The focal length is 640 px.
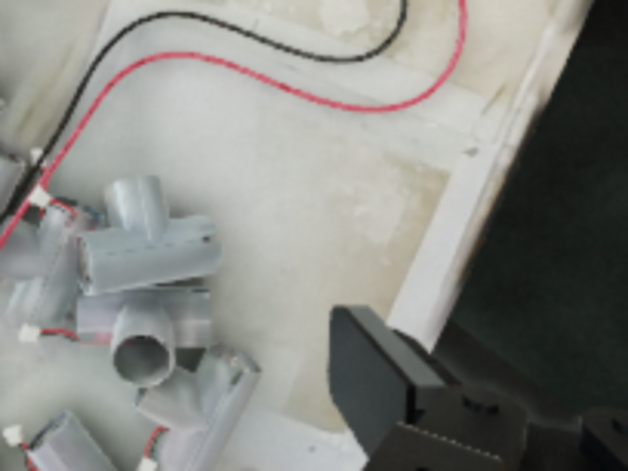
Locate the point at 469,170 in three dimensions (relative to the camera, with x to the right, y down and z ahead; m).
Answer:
(0.080, -0.040, 0.401)

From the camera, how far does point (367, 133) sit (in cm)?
38.5

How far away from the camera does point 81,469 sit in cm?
35.6

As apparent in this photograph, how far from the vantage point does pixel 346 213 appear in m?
0.39

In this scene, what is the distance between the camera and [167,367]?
0.34m

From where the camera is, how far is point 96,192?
0.36 m

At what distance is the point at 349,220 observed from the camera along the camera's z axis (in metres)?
0.39

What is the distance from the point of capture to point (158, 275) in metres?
0.33

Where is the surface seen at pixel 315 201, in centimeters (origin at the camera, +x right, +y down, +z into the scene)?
(-0.3, -2.1, 38.6)

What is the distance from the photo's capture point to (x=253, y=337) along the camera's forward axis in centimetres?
39.4

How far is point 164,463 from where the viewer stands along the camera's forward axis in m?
0.37

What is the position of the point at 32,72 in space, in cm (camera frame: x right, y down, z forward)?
(-16.0, -9.3, 33.5)
